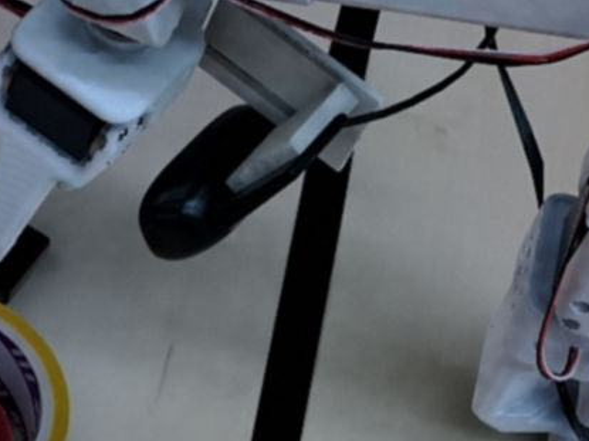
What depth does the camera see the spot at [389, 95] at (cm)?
78.3 cm
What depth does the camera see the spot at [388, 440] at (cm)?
67.9 cm
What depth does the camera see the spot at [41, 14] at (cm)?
57.4 cm
